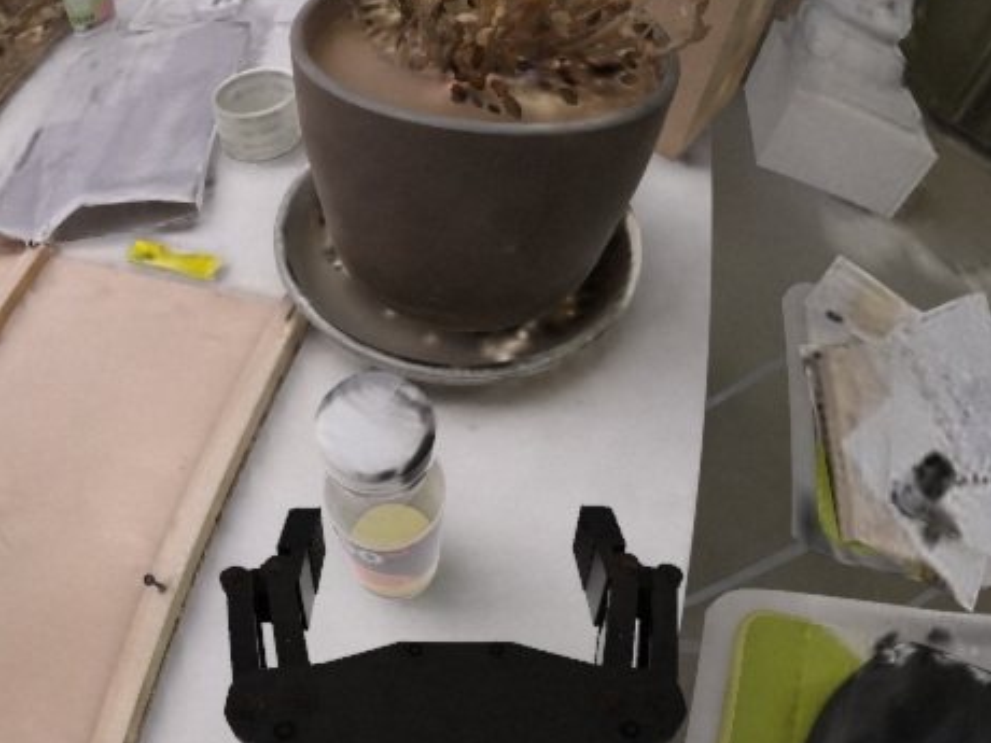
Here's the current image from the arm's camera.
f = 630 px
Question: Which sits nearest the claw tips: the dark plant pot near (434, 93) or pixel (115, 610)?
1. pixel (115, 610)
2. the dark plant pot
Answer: 2.

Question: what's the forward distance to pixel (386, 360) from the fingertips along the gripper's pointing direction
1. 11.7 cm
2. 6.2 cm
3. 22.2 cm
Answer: 3.

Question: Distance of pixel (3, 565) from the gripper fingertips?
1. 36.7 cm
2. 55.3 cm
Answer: 1.

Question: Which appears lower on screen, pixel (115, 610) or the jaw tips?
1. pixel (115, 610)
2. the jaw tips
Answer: 1.

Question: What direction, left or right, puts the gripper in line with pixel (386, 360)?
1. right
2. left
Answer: 2.

